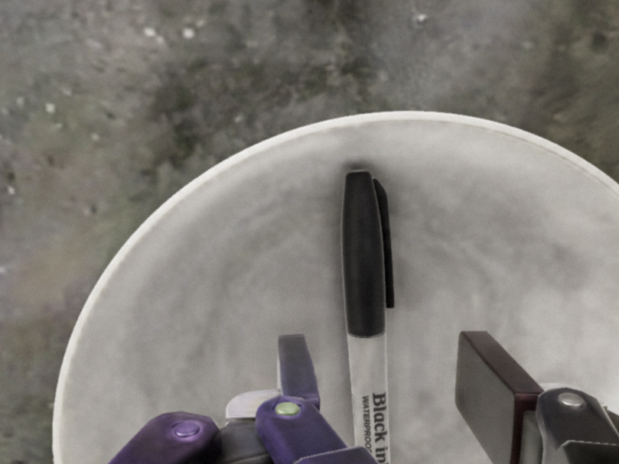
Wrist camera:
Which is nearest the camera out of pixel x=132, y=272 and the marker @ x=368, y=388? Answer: pixel x=132, y=272
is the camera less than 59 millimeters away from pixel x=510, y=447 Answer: nope
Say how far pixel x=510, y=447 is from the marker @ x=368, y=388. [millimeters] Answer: 71 millimeters
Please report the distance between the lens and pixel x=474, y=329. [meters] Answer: 0.231 meters
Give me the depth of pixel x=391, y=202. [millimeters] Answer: 213 millimeters
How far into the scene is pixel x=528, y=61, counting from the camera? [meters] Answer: 0.216 meters
